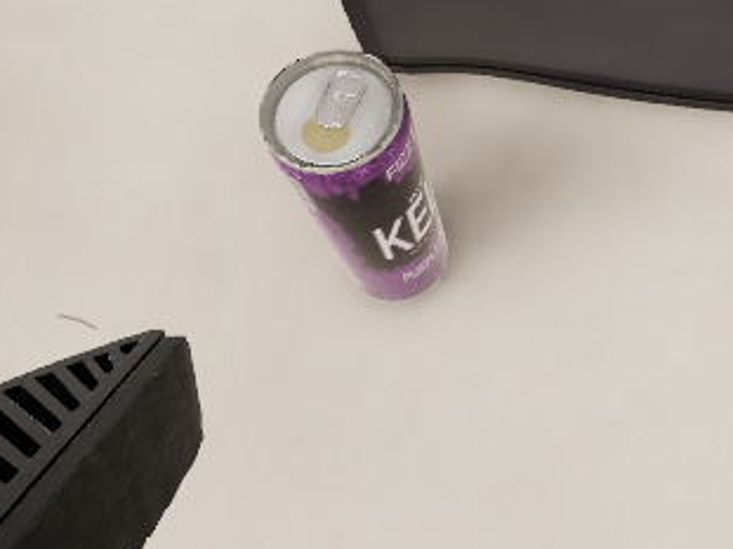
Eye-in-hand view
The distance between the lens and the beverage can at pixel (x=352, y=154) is 28 cm.
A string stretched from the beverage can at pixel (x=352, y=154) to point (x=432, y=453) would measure 17 cm.
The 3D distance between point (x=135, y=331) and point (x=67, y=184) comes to 11 cm.
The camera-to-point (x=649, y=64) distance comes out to 39 cm.
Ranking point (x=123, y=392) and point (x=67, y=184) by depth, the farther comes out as point (x=67, y=184).
